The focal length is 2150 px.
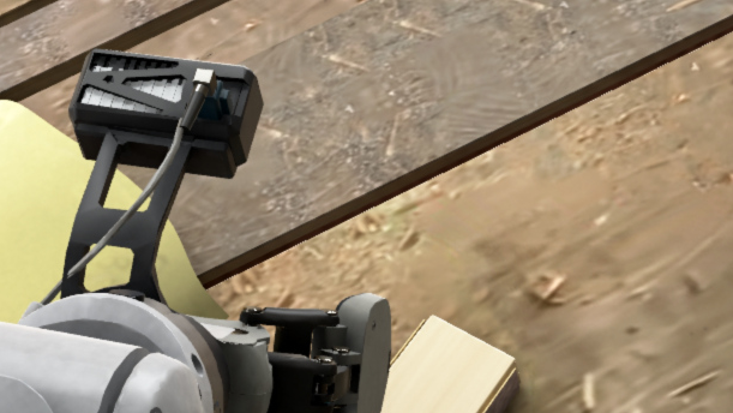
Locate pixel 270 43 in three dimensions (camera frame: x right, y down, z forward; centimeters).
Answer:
(-5.3, -8.9, 118.0)

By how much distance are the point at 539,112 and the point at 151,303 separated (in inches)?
15.62

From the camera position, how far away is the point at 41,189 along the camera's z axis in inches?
43.51

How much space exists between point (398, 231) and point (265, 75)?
0.130 meters

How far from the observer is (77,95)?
0.817m

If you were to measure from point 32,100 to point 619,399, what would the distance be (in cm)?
38.2

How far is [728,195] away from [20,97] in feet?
1.309

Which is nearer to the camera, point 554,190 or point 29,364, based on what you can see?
point 29,364

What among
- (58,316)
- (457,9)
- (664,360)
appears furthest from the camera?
(457,9)

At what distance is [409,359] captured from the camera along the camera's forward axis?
1018mm

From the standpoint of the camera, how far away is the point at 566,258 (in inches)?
41.75

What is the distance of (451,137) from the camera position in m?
1.115

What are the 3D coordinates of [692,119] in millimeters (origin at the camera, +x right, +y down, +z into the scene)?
(166, -44, 1094)

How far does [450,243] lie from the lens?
1.079m

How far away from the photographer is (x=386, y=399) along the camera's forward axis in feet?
3.309

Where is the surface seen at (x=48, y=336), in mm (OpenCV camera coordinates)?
(-100, 41, 677)

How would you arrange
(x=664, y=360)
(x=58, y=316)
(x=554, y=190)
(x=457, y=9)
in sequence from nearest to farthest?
(x=58, y=316), (x=664, y=360), (x=554, y=190), (x=457, y=9)

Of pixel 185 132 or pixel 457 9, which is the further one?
pixel 457 9

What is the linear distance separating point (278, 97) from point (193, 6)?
0.091 meters

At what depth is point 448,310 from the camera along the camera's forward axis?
1057 millimetres

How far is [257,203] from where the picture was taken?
1.114 meters

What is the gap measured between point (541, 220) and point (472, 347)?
9.3 cm
